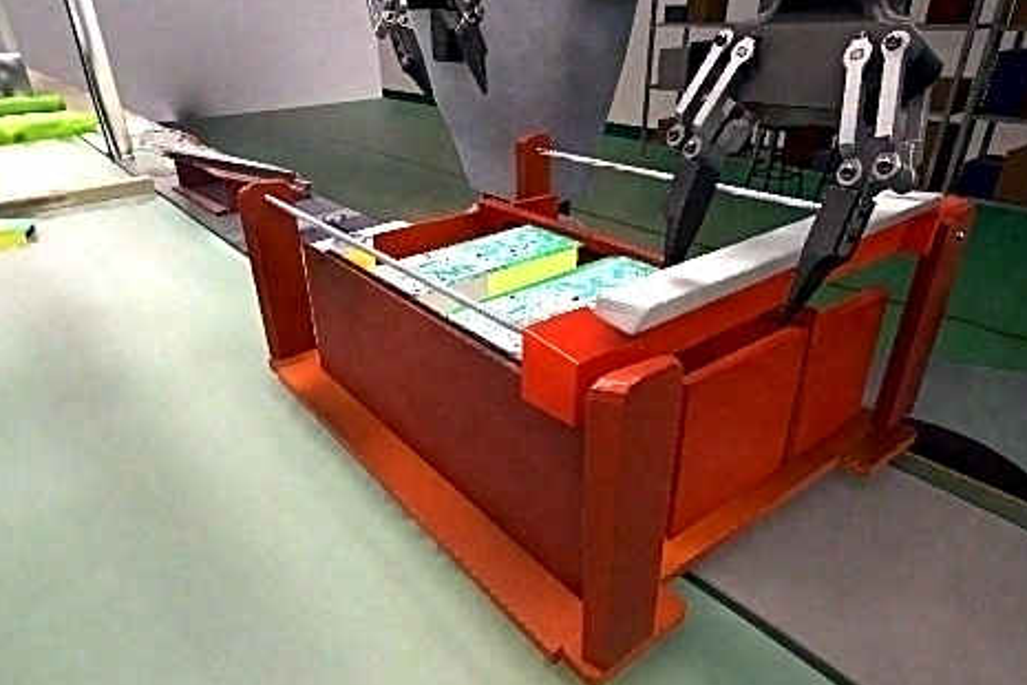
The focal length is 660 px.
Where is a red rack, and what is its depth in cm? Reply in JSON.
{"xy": [623, 440], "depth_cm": 25.3}
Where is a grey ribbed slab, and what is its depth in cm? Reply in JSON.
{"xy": [235, 164], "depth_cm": 112.2}
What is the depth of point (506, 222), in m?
0.602
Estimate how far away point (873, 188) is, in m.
0.270
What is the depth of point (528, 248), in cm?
52.5
